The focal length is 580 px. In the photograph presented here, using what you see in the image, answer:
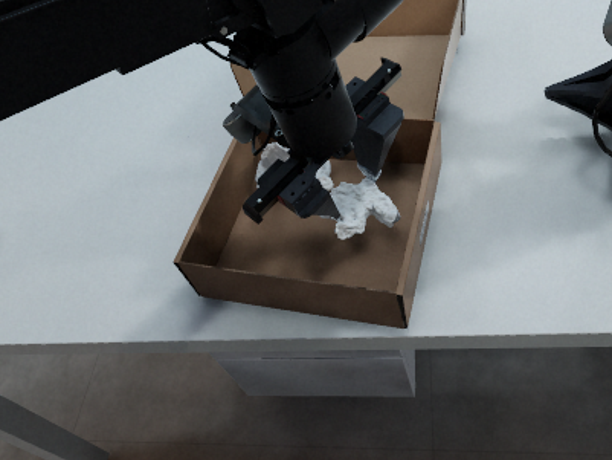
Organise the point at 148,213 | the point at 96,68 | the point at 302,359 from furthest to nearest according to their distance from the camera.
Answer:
the point at 302,359 → the point at 148,213 → the point at 96,68

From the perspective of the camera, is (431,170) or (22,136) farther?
(22,136)

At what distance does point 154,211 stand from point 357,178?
0.753ft

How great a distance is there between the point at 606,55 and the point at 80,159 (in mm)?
628

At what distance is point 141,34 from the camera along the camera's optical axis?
28.9 cm

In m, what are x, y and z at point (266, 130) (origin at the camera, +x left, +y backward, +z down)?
(0.032, -0.472, -0.082)

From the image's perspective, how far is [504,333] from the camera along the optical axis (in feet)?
1.536

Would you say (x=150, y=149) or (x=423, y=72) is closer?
(x=423, y=72)

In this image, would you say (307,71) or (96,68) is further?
(307,71)

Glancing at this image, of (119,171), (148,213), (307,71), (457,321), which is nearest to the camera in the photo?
(307,71)

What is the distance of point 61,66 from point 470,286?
1.199 feet

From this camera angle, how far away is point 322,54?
36.7cm

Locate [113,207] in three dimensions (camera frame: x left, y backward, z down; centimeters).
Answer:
(22.0, -66.7, -2.7)

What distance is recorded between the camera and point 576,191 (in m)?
0.526

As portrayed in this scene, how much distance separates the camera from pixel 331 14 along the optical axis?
0.354 meters

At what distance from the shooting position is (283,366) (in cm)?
109.2

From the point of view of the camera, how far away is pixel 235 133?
0.496 metres

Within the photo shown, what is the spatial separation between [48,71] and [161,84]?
0.534m

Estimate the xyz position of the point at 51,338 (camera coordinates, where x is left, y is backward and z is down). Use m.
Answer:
(0.251, -0.581, 0.106)

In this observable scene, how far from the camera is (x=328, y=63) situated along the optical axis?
0.376 metres

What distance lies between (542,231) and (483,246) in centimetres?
5.4

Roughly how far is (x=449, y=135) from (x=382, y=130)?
0.171 meters

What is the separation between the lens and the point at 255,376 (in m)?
1.152
